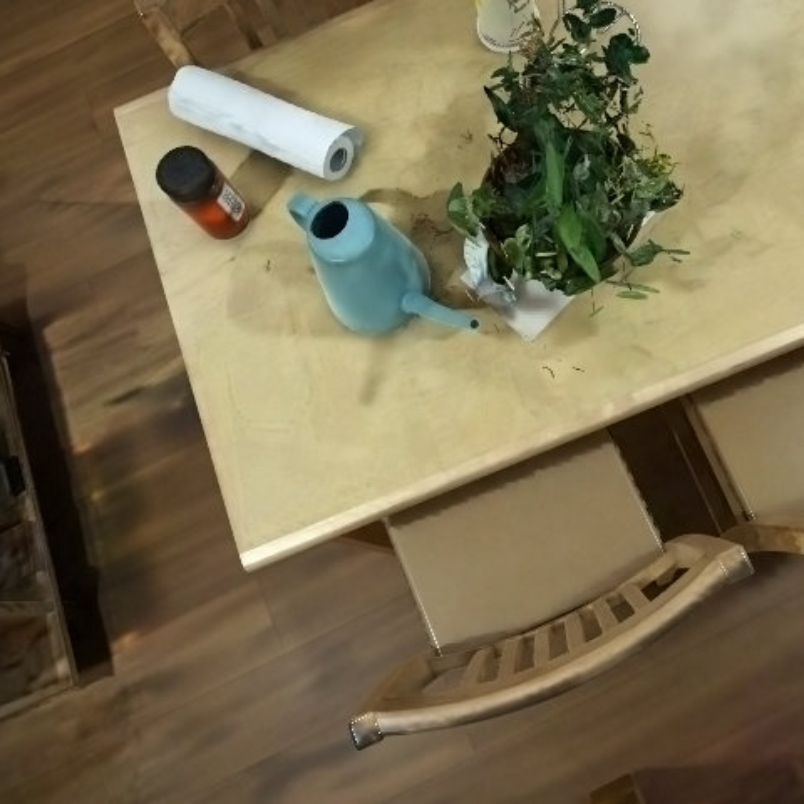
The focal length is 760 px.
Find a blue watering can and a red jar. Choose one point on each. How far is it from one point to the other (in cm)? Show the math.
Blue watering can: at (364, 270), depth ≈ 90.0 cm
Red jar: at (225, 200), depth ≈ 102.7 cm
Offset in the image plane ≈ 24.1 cm
Depth offset = 102.7 − 90.0 = 12.7 cm
Total distance = √(offset in the image plane² + depth offset²) = √(24.1² + 12.7²) = 27.2 cm
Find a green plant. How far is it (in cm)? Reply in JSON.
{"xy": [538, 225], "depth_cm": 86.4}
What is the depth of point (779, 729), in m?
1.523
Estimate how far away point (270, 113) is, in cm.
105.8
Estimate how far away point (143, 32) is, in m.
2.140
